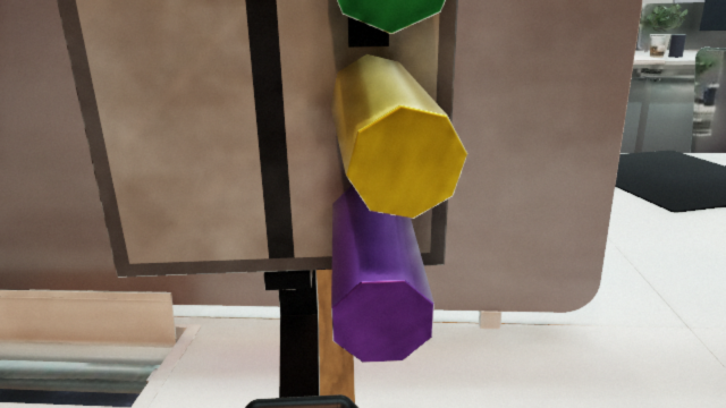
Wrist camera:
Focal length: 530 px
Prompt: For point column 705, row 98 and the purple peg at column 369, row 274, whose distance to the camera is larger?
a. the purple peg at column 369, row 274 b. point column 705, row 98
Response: b

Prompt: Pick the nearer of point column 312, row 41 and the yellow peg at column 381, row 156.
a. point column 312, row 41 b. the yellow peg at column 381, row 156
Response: b

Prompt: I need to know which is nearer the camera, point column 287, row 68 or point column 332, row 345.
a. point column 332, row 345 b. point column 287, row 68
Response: b

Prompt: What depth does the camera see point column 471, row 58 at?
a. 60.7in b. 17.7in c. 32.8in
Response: b

